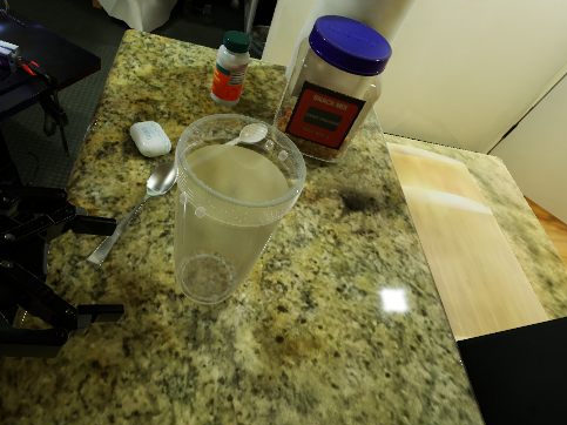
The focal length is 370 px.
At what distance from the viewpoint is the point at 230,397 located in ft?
1.123

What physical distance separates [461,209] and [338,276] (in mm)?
450

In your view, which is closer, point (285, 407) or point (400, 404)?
point (285, 407)

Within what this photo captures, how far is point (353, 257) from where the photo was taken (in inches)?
19.95

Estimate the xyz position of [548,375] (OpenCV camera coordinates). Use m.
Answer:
(0.298, 0.186, 0.434)

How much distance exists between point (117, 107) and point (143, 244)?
25.1cm

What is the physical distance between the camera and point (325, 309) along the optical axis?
0.440 metres

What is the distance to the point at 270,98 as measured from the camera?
2.261 ft

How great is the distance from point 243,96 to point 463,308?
0.519 metres

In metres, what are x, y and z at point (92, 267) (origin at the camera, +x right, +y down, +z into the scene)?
(-0.207, 0.059, 0.379)

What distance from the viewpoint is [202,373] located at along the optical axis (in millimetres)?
347

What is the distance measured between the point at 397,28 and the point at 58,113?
0.773 m

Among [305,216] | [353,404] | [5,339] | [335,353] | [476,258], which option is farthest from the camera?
[476,258]

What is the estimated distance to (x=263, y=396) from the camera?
35.3 cm

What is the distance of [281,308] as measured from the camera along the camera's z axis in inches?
16.60

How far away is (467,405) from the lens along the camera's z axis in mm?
420

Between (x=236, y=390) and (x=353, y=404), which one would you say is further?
(x=353, y=404)
